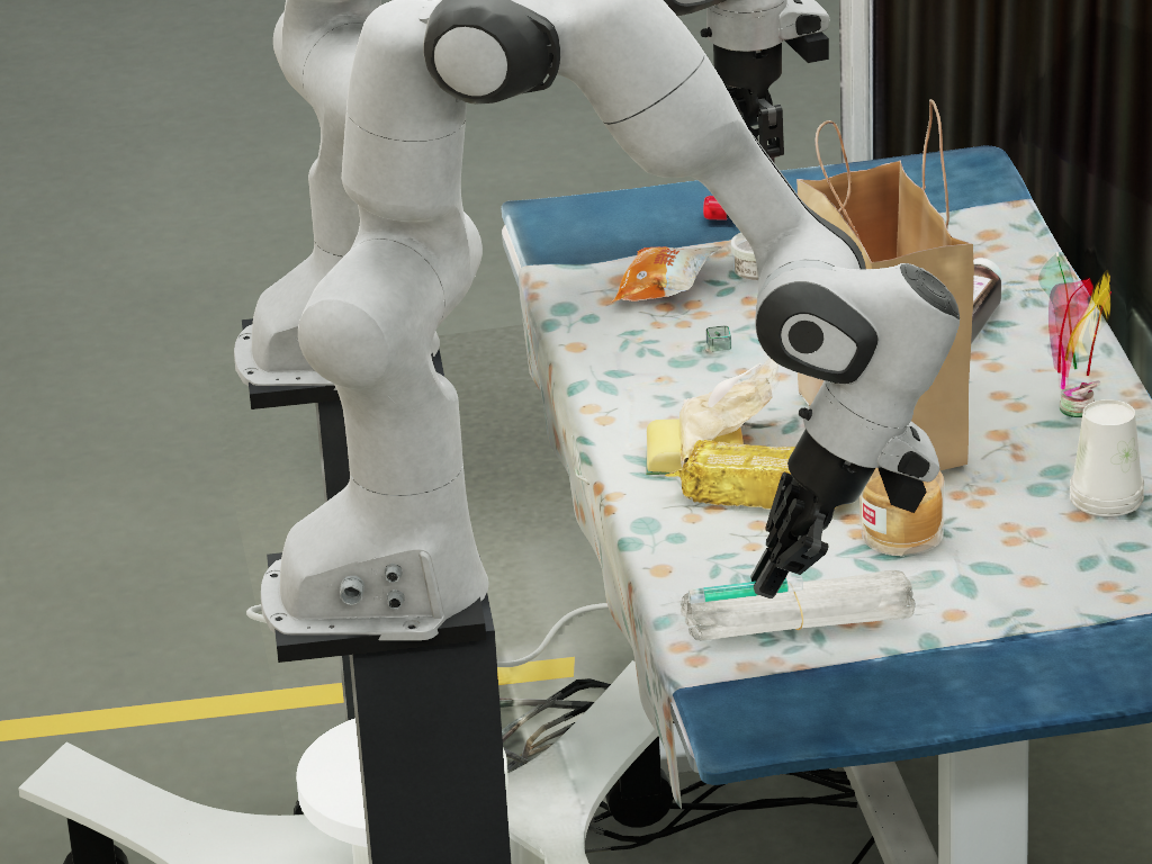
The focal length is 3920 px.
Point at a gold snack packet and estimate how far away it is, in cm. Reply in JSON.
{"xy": [746, 479], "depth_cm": 397.5}
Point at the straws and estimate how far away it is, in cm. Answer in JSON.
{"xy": [817, 597], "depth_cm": 376.9}
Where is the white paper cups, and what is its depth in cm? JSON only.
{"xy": [1095, 470], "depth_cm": 392.8}
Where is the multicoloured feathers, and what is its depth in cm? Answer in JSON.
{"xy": [1074, 299], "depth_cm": 405.1}
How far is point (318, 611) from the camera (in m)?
3.810
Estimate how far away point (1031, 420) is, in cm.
411.8
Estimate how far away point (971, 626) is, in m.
3.782
